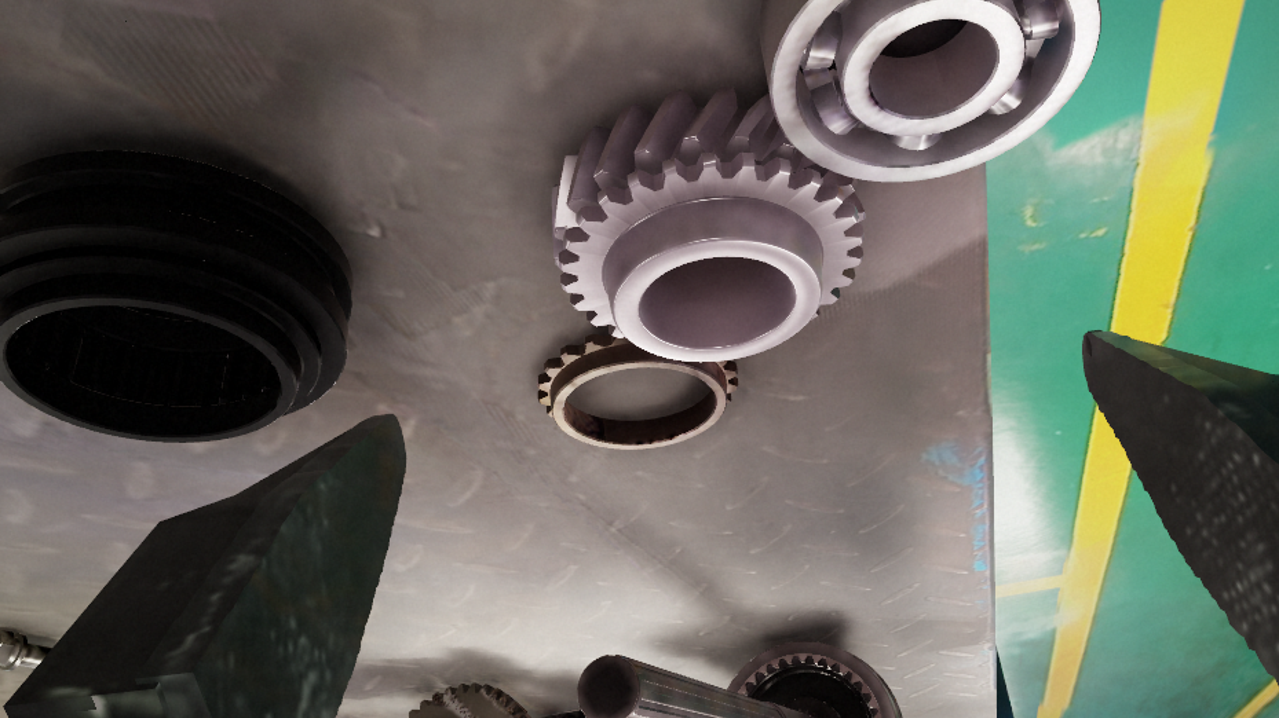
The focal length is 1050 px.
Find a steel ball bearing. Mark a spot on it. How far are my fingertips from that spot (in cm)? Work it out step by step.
Where the fingertips would meet: at (736, 374), depth ≈ 14.2 cm
Steel ball bearing: at (1053, 35), depth ≈ 16.6 cm
Ahead = object depth − fingertip depth = 16.6 − 14.2 = 2.4 cm
Right of the fingertips ≈ 5.1 cm
Down from the fingertips ≈ -5.3 cm
Total distance = √(ahead² + right² + down²) = √(2.4² + 5.1² + (-5.3)²) = 7.7 cm
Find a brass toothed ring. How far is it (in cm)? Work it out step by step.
Pixel: (551, 383)
Edges: (538, 375), (721, 416)
Size in the image = √((721 − 538)² + (416 − 375)²) = 188 px
Physical size ≈ 4.7 cm
Depth = focal length × physical size ÷ size in the image = 1050 × 4.7 ÷ 188 = 26.2 cm
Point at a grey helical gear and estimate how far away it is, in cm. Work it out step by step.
Pixel: (742, 248)
Edges: (597, 125), (801, 329)
Size in the image = √((801 − 597)² + (329 − 125)²) = 288 px
Physical size ≈ 5.4 cm
Depth = focal length × physical size ÷ size in the image = 1050 × 5.4 ÷ 288 = 19.7 cm
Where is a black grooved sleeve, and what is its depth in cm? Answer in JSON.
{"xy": [72, 334], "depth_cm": 21.0}
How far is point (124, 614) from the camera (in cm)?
8.5
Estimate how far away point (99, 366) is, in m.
0.212
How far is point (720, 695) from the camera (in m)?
0.302
